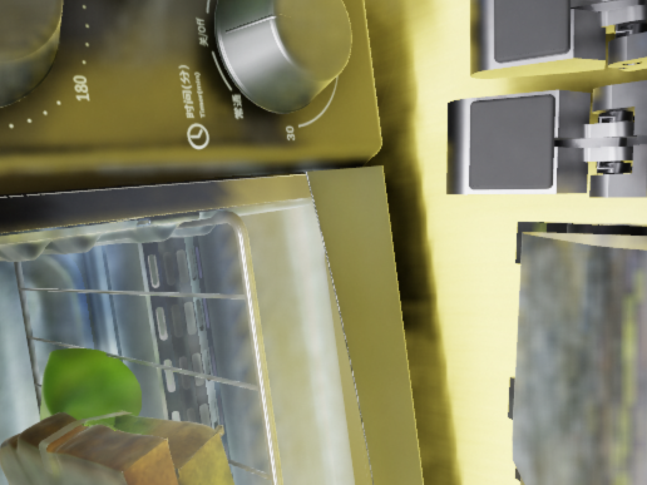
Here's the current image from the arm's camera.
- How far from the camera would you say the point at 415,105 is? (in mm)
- Approx. 205 millimetres
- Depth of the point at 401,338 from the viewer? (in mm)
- Approx. 188 millimetres
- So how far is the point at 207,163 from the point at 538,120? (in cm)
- Approx. 7.6 centimetres
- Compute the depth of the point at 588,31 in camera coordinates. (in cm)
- Approx. 13.1 centimetres
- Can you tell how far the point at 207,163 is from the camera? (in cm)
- Approx. 14.0 centimetres
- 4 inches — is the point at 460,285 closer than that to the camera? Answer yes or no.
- No
